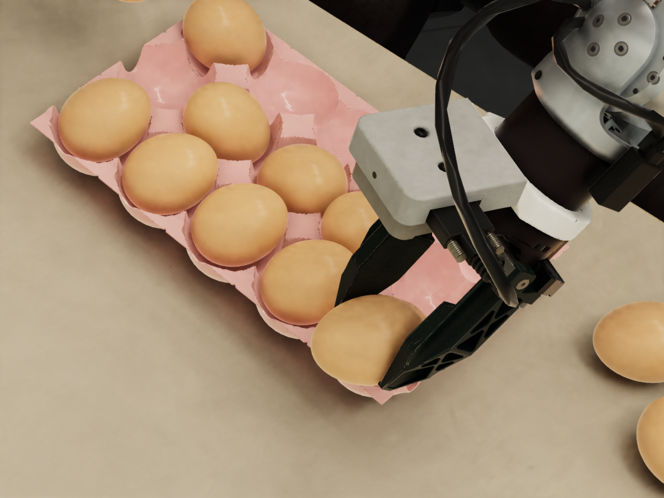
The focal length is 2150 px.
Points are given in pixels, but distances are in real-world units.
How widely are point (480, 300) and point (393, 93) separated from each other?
0.279 metres

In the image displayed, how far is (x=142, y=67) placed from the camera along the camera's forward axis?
3.665 feet

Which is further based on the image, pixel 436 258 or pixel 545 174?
pixel 436 258

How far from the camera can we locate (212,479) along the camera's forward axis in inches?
38.58

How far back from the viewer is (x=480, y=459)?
3.292 feet

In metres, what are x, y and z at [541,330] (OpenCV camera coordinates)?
(0.103, 0.040, 1.057)

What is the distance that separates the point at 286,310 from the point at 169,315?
0.207 ft

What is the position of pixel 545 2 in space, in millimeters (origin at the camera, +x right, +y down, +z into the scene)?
(132, -153, 1327)

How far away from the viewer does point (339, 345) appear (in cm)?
91.8

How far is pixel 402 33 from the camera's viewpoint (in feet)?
4.611

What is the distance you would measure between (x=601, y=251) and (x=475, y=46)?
4.125ft

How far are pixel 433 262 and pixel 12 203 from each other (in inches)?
8.37

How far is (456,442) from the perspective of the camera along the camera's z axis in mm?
1008

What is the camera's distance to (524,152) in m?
0.873

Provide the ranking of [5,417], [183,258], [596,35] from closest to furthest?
[596,35], [5,417], [183,258]

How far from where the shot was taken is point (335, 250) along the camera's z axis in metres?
1.006

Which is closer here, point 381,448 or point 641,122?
point 641,122
